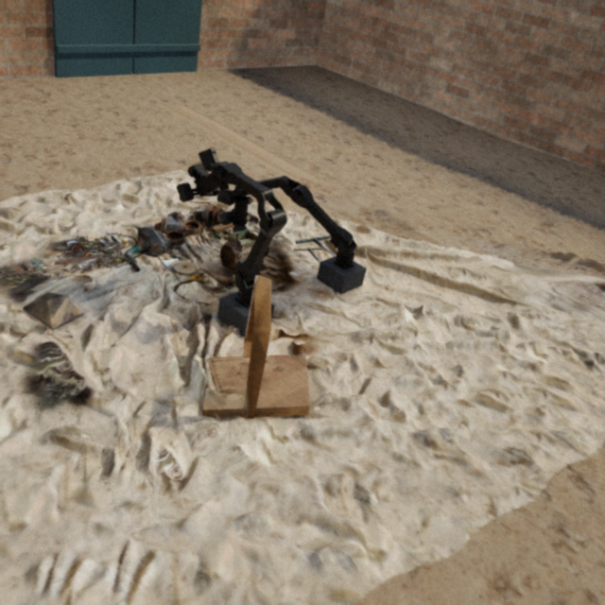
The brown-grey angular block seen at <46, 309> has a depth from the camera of 2.11 m.
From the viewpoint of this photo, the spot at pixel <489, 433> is 2.02 m away.
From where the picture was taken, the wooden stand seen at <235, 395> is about 1.90 m away.
